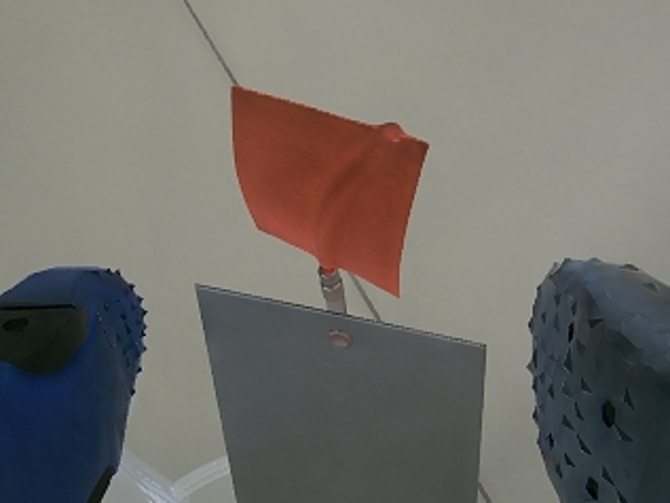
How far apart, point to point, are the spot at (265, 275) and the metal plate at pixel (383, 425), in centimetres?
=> 12.7 cm
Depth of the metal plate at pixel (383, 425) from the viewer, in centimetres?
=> 16.2 cm
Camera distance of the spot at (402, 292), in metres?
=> 0.276 m
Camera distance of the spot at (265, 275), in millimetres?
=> 284 mm
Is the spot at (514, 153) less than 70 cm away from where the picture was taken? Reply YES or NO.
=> YES
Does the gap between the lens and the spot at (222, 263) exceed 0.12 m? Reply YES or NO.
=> YES
